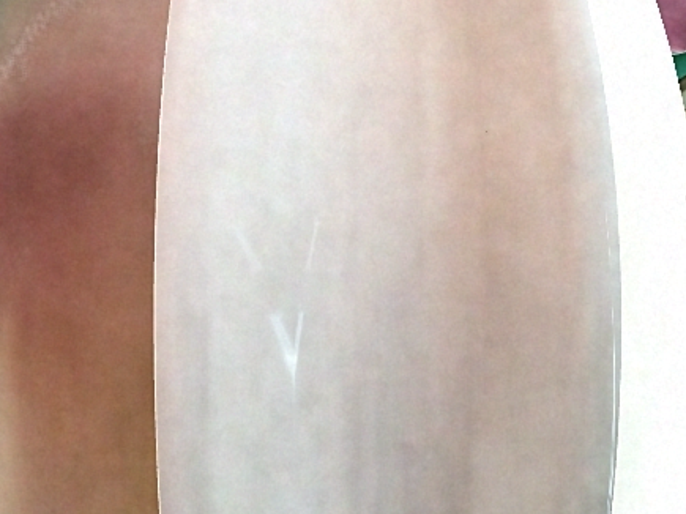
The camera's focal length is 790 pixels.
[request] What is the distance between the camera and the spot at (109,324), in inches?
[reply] 3.3 in
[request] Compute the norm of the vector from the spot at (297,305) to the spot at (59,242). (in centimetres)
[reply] 5.9 cm
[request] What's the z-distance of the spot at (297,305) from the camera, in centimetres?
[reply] 4.0 cm
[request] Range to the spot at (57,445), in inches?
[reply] 3.4 in
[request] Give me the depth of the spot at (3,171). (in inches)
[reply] 3.9 in
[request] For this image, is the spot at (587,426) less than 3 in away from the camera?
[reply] Yes
